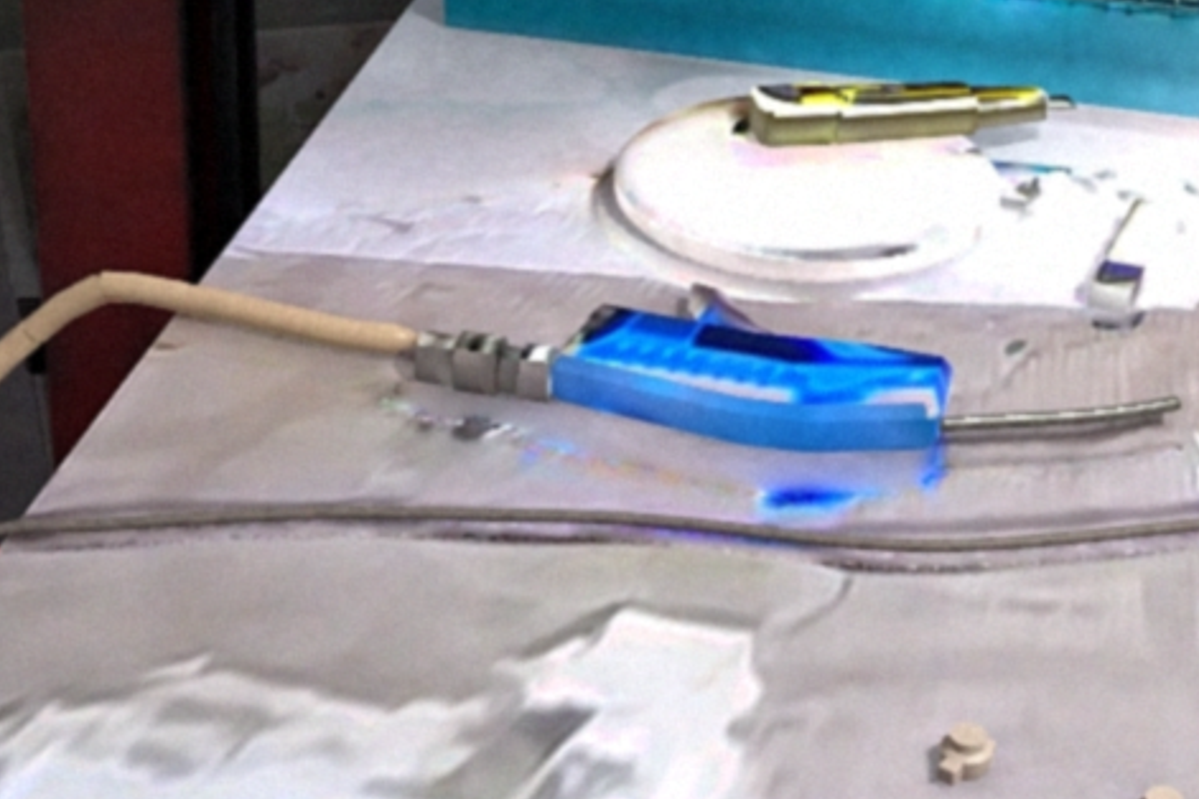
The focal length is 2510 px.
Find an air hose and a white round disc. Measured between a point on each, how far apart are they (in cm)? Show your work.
Air hose: pixel (192, 301), depth ~ 101.2 cm
White round disc: pixel (719, 209), depth ~ 110.8 cm
Difference across the image ~ 21.0 cm
Depth difference = 110.8 - 101.2 = 9.6 cm
Total distance = sqrt(difference across the image**2 + depth difference**2) = sqrt(21.0**2 + 9.6**2) = 23.1 cm
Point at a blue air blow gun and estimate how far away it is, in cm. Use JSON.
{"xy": [815, 380], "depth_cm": 96.2}
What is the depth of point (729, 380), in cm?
95.8
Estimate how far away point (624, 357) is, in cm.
96.9
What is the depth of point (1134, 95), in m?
1.274
